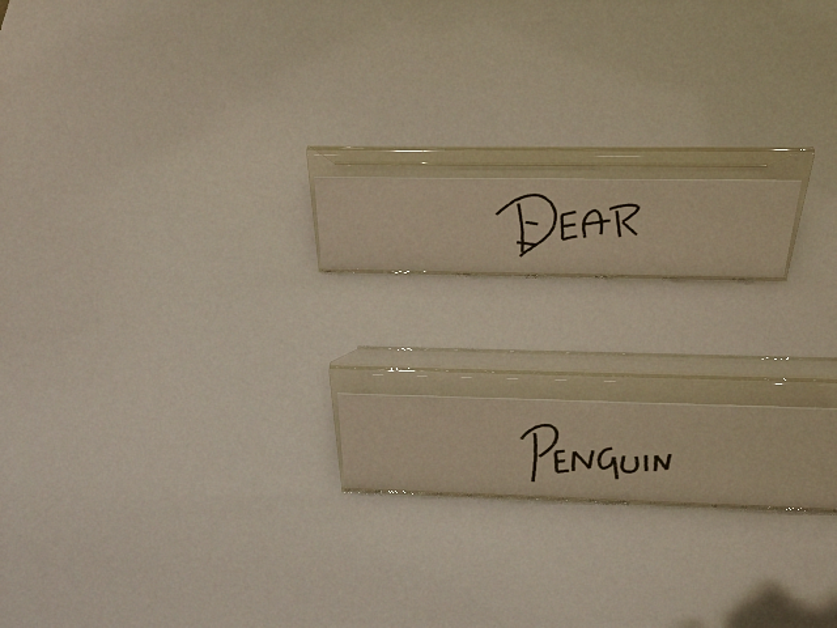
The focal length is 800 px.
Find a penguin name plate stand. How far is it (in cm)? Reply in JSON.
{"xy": [521, 420], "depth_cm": 28.1}
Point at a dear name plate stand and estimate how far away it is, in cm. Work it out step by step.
Location: (746, 224)
Opposite edges: (312, 212), (801, 214)
Apparent size = sqrt((801 - 312)^2 + (214 - 212)^2) = 489 px
Real size: about 19.8 cm
Depth = focal length * real size / apparent size = 800 * 19.8 / 489 = 32.4 cm
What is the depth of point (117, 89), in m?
0.419
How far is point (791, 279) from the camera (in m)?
0.335
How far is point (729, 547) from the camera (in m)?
0.286
